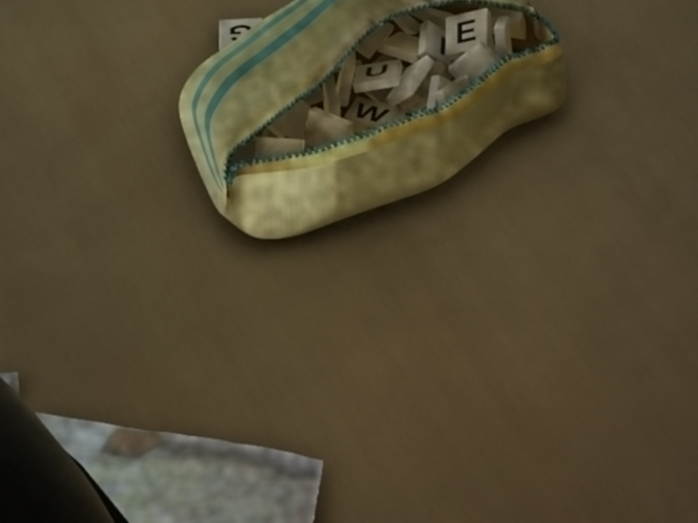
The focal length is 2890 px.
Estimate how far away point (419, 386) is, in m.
1.10
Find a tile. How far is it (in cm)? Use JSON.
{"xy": [474, 22], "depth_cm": 118.9}
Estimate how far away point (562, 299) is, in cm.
112.7
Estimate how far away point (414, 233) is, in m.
1.15
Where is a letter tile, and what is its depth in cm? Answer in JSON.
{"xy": [391, 69], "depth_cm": 118.8}
